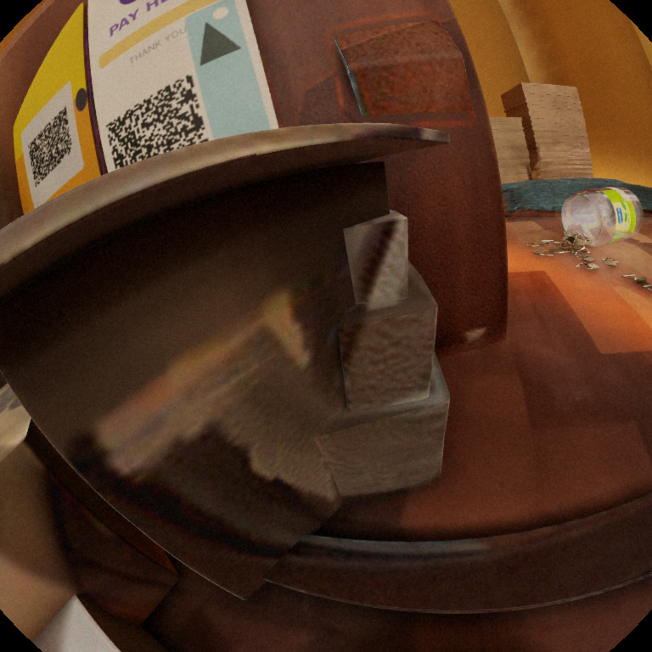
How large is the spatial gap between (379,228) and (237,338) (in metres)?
0.044

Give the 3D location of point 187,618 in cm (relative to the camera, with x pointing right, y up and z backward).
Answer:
(-5.4, -11.5, -6.7)

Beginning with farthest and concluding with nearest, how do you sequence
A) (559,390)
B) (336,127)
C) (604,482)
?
(559,390) > (604,482) > (336,127)

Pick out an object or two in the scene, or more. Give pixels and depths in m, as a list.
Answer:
- wooden offcuts (374,345): 0.078 m
- long dark flat strip (447,576): 0.065 m

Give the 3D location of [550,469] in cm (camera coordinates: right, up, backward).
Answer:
(9.5, -6.1, -9.1)

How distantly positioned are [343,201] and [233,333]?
0.140 feet

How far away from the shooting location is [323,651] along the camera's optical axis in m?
0.054

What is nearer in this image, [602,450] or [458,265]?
[602,450]

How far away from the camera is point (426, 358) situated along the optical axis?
81 mm

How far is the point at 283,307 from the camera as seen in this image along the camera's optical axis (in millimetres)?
69

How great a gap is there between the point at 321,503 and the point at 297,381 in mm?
55

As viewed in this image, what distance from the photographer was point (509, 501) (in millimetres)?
87

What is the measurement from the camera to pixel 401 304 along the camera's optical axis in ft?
0.261

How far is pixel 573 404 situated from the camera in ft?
0.370

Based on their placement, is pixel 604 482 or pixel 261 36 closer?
pixel 604 482

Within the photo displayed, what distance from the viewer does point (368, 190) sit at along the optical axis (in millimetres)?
78

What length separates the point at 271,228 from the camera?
0.060m

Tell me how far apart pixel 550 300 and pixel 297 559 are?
258 mm
